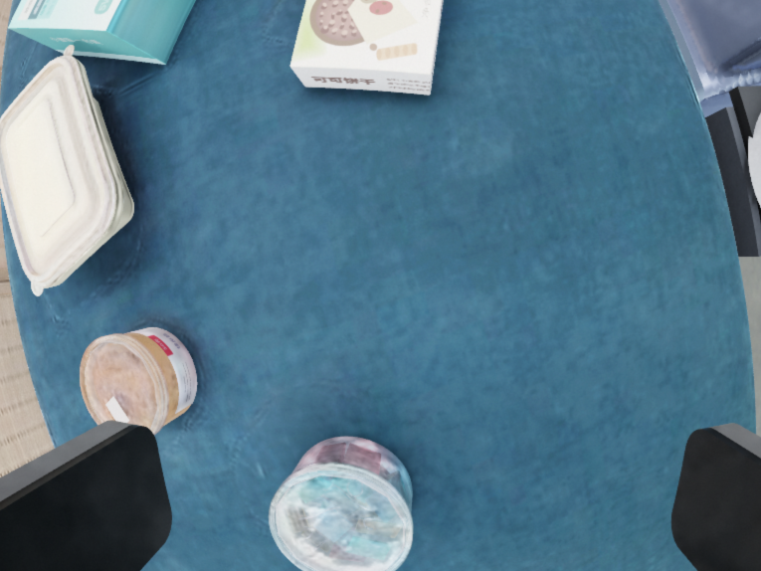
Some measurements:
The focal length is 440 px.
Quick one: fingertip distance to the lidded food container at x=125, y=216? (in inches)
Approx. 13.9 in.
Still short of the orange-brown jar at x=175, y=357 after the jaws advance 6 in straight ahead?
Yep.
Is the orange-brown jar at x=175, y=357 left or right of the robot hand?
Left.
I need the distance from the fingertips to the spot at pixel x=416, y=17. (in inches)
Approx. 11.8 in.
